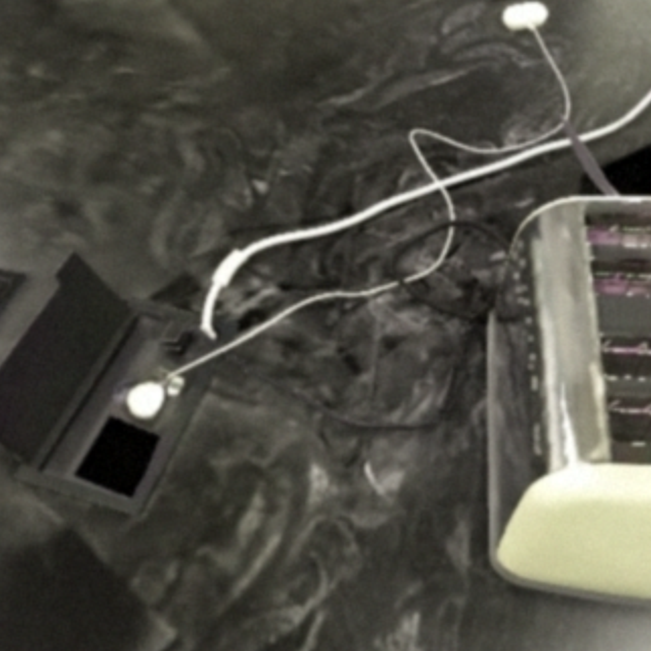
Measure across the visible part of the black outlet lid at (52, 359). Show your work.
Actual size: about 7.6 cm
Edge pixels: (20, 335), (82, 381)
Size in pixels = sqrt((82 - 20)^2 + (381 - 335)^2) = 77 px
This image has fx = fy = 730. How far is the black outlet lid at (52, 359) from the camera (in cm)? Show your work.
Distance from the camera = focal length * actual size / size in pixels = 730 * 7.6 / 77 = 72.1 cm
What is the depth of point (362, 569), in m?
0.59
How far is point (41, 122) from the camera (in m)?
0.98
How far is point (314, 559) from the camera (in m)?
0.60
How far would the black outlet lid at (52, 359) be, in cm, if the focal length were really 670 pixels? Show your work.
Distance from the camera = focal length * actual size / size in pixels = 670 * 7.6 / 77 = 66.1 cm
